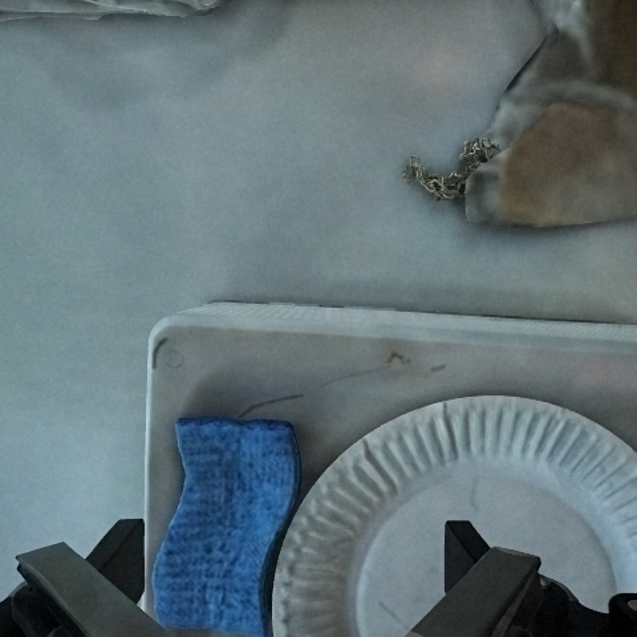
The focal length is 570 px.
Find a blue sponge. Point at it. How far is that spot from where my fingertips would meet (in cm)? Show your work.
Where the fingertips would meet: pixel (295, 533), depth ≈ 17.4 cm
Blue sponge: pixel (236, 510), depth ≈ 29.2 cm
Ahead = object depth - fingertip depth = 29.2 - 17.4 = 11.8 cm
Right of the fingertips ≈ -3.2 cm
Down from the fingertips ≈ 3.3 cm
Total distance = √(ahead² + right² + down²) = √(11.8² + (-3.2)² + 3.3²) = 12.7 cm
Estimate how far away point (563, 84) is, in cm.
42.2
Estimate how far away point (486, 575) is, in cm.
10.7
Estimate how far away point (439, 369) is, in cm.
30.0
